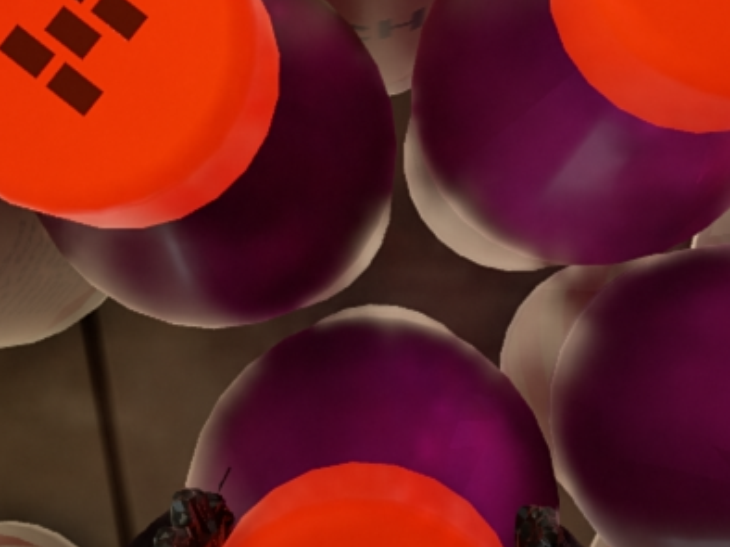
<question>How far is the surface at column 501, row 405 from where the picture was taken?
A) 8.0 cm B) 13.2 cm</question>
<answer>B</answer>
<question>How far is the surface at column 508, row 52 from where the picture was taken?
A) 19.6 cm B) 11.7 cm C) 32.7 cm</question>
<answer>B</answer>
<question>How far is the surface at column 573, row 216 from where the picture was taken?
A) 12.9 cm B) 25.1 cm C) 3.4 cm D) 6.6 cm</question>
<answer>A</answer>
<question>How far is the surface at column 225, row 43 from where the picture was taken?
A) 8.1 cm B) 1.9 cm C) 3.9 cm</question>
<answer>A</answer>
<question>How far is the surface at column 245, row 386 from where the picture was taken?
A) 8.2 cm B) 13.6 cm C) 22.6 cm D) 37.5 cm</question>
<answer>B</answer>
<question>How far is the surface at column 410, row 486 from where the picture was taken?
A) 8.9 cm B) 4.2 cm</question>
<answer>A</answer>
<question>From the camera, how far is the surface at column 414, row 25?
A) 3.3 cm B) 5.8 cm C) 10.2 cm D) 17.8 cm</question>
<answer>D</answer>
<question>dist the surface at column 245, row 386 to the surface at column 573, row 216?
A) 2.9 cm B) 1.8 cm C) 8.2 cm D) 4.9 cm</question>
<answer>D</answer>
